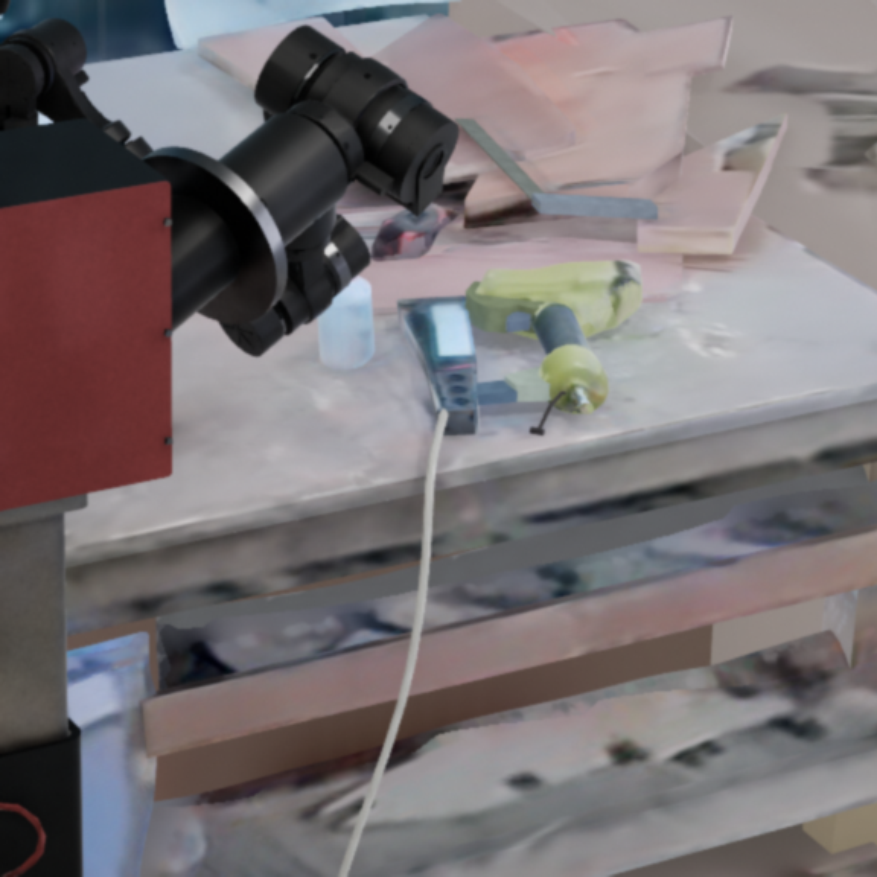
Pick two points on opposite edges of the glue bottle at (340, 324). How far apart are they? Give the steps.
Physical size ≈ 5.6 cm
Edge pixels: (318, 326), (372, 323)
Apparent size = √((372 − 318)² + (326 − 323)²) = 54 px
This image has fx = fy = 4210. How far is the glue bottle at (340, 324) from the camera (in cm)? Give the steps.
Distance from the camera = focal length × physical size ÷ apparent size = 4210 × 5.6 ÷ 54 = 436.6 cm
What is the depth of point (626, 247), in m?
4.660
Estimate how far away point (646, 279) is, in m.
4.576
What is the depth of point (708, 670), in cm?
458.2
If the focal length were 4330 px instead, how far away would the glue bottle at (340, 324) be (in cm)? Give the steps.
Distance from the camera = focal length × physical size ÷ apparent size = 4330 × 5.6 ÷ 54 = 449.0 cm
